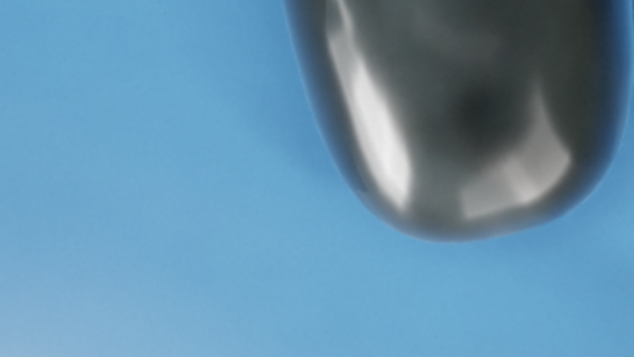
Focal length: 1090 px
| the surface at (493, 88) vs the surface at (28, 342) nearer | the surface at (493, 88) |
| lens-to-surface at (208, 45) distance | 0.22 m |
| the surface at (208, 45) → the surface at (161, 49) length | 0.01 m |
